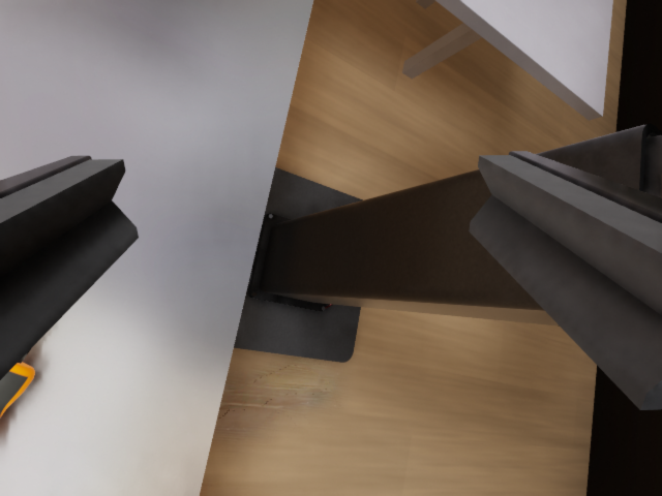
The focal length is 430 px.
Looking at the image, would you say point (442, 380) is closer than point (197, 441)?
No

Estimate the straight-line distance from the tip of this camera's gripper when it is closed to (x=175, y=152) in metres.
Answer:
0.190

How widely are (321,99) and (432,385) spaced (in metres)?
0.872

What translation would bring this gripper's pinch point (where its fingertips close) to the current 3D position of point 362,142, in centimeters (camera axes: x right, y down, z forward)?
(9.4, -27.5, 106.6)

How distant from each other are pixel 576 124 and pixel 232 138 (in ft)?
6.150

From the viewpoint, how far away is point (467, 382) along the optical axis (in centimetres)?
133.6

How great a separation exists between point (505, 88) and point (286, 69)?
1.445 metres

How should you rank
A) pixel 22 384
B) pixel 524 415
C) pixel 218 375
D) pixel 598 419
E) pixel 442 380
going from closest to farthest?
pixel 22 384
pixel 218 375
pixel 442 380
pixel 524 415
pixel 598 419

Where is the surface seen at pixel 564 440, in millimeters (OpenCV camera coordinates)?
(862, 713, 1580)

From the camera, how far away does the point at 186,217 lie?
0.912 feet

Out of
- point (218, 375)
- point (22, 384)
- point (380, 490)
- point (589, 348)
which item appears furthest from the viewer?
point (380, 490)

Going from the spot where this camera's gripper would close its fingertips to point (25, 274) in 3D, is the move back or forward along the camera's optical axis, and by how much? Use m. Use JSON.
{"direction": "back", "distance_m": 0.049}

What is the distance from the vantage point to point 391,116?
1.244 meters

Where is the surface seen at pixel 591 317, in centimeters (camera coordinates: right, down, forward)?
(3.8, 1.0, 6.3)

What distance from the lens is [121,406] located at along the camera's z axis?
252 mm

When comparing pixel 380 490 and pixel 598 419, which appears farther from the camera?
pixel 598 419

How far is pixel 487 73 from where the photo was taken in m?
1.486

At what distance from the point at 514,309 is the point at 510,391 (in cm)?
118.1

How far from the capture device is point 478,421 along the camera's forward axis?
1.351 metres

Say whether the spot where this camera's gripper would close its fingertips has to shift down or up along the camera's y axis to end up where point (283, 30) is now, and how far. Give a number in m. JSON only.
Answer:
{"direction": "up", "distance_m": 0.147}

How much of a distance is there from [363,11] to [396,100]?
0.860 ft

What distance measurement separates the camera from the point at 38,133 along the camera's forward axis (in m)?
0.239

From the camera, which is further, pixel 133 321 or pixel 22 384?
pixel 133 321

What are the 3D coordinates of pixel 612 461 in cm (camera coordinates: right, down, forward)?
(104.8, 79.4, 158.9)

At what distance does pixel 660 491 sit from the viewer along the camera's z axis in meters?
1.451

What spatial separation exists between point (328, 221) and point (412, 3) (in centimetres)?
94.2

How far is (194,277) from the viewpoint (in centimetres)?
27.8
